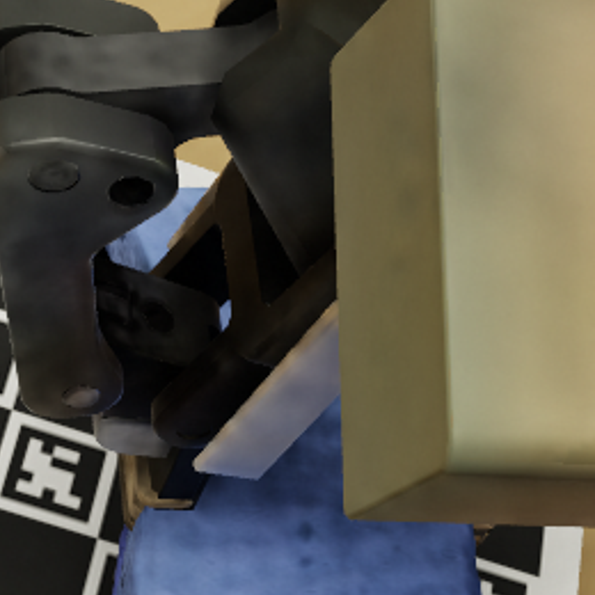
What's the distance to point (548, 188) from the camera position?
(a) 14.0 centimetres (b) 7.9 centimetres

(a)

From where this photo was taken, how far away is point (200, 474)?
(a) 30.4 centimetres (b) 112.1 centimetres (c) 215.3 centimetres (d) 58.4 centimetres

(a)

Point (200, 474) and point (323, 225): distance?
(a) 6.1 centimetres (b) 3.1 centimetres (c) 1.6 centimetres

(a)

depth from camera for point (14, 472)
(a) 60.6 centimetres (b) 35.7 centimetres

(b)

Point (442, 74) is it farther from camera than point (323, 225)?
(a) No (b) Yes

(a)

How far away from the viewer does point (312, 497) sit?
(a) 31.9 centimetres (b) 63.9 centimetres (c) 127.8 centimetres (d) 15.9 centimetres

(a)

